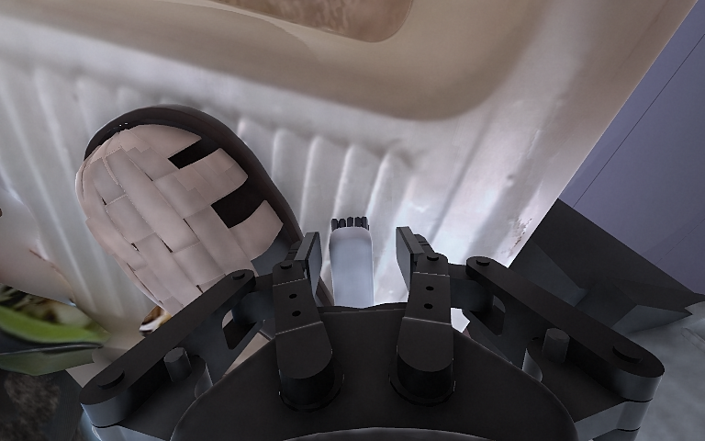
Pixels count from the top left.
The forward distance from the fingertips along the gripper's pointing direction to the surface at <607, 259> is 9 centimetres.
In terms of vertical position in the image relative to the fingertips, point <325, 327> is further down.
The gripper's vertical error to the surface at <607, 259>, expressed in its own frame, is 6 centimetres down.
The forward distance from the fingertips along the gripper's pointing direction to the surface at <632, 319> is 1 centimetre.
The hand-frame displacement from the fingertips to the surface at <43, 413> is 25 centimetres to the left, 15 centimetres down and 1 centimetre forward.
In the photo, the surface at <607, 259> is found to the right of the gripper.
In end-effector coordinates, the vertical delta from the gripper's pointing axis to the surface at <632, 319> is 6 centimetres down.
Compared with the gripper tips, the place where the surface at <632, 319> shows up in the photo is lower.
